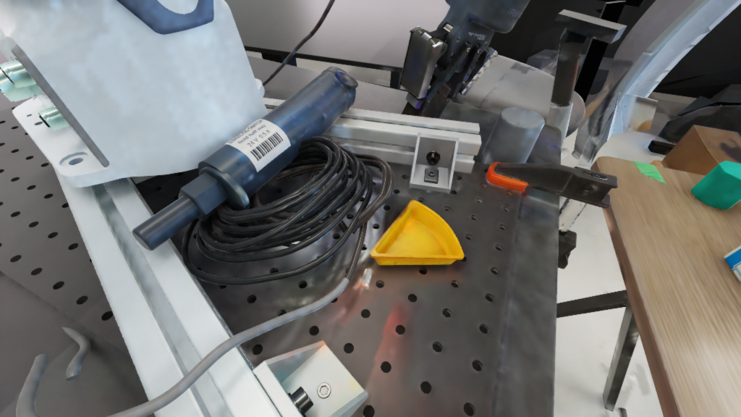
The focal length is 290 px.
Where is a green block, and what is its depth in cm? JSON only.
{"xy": [723, 177], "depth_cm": 32.3}
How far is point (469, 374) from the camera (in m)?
0.181
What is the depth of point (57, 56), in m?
0.162
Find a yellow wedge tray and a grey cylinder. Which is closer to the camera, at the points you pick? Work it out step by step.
Yellow wedge tray: at (409, 245), depth ≈ 24.1 cm
Grey cylinder: at (518, 130), depth ≈ 29.5 cm
Comparison: 24.1 < 29.5
Closer: yellow wedge tray
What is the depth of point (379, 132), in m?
0.302
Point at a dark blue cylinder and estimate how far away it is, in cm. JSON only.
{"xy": [271, 140], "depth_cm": 22.7}
